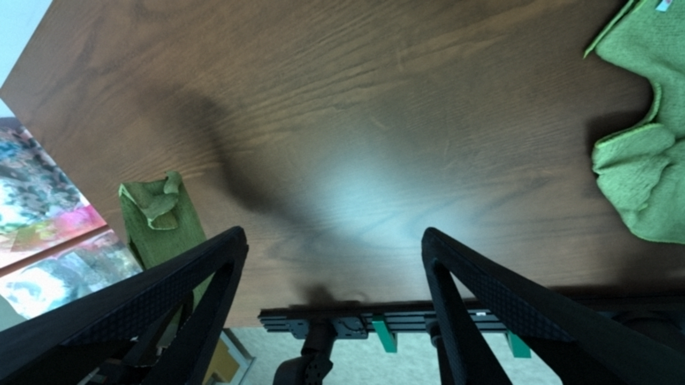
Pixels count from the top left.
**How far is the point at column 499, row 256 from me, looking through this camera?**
32.0 centimetres

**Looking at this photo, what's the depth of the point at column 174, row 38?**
31.0 centimetres

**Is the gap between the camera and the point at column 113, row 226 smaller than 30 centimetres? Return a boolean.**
false

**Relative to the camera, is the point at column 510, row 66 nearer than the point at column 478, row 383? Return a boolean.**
false

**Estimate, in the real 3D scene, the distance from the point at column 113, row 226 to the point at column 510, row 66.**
94.0 centimetres

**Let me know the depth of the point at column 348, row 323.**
43.3 centimetres

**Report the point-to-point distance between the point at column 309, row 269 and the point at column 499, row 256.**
35.0 centimetres

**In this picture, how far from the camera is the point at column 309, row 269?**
43.9 centimetres

